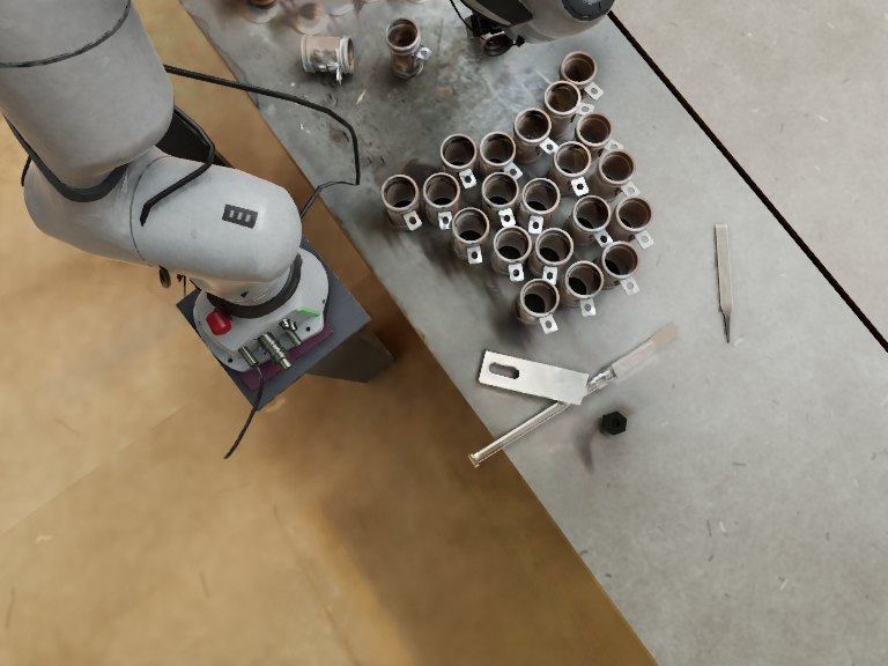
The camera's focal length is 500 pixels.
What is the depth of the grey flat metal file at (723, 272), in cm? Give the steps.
Real span: about 19.6 cm
Edges: (720, 224), (728, 343)
Span in pixels = sqrt((728 - 720)^2 + (343 - 224)^2) = 119 px
Depth = focal length * real span / span in pixels = 500 * 19.6 / 119 = 82.4 cm
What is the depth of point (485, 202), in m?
0.775
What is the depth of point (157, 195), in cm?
42.6
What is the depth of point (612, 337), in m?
0.814
